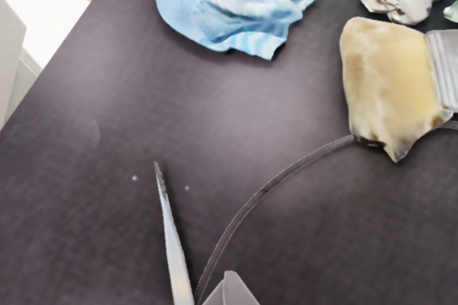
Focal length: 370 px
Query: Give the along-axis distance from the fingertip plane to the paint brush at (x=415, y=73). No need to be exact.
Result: 4 inches
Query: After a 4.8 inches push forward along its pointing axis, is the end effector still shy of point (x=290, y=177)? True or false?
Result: False
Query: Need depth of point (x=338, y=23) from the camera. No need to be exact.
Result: 8 inches
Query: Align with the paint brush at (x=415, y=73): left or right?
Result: Right
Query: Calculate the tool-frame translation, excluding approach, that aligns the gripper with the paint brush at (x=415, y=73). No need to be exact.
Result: Right by 4 inches; up by 2 inches
